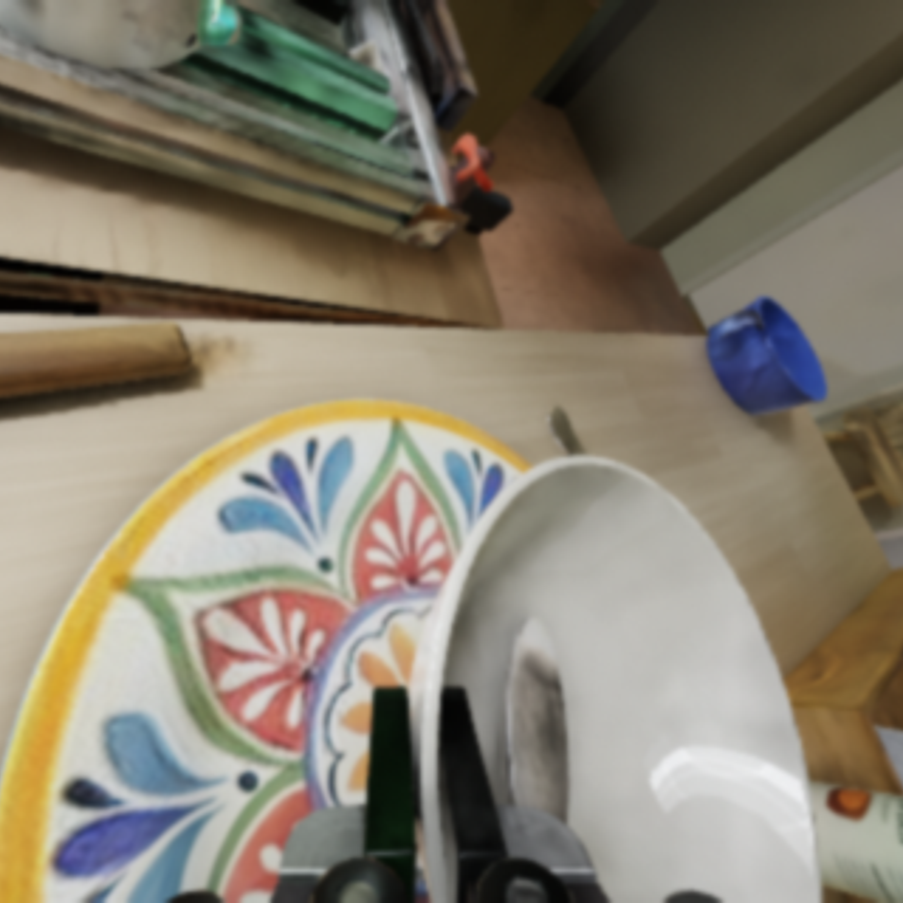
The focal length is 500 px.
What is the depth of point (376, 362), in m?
0.254
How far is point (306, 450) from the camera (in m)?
0.195
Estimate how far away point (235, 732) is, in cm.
15.8
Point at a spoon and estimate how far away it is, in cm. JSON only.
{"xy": [537, 678], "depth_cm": 16.1}
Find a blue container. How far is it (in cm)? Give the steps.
Position in the image: (780, 373)
Edges: (735, 313), (791, 408)
Size in the image = sqrt((791 - 735)**2 + (408 - 313)**2) = 110 px
True size ~ 10.1 cm
Distance = focal length * true size / size in the image = 500 * 10.1 / 110 = 45.9 cm
